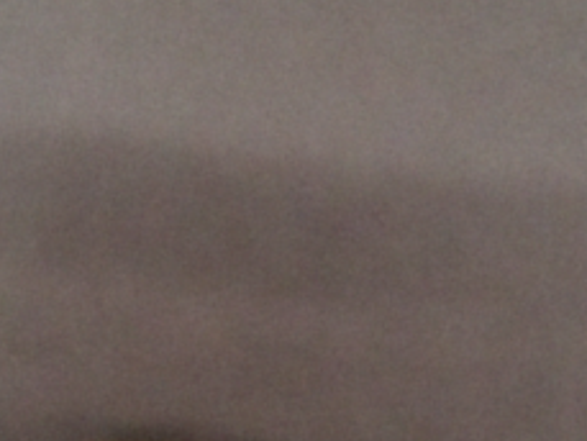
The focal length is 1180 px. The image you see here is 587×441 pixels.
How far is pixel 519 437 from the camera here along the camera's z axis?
12.82 inches

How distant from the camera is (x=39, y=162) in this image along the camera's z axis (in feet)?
1.029

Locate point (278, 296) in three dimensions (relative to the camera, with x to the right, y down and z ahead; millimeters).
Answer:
(-4, 21, 319)

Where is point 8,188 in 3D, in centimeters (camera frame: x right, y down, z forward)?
(-7.6, -0.9, 31.3)

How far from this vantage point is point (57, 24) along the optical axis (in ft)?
1.024

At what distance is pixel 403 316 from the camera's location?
0.322 meters

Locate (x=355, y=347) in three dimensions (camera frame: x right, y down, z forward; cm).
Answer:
(1.7, 3.5, 32.1)

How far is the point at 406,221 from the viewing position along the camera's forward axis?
0.321 meters

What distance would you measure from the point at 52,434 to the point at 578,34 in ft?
0.584

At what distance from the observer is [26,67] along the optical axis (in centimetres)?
31.2

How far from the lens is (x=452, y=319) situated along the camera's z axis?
0.323m

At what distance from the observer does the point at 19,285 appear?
315 mm

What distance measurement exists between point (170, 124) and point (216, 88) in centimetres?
1.6

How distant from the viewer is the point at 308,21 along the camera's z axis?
316 mm
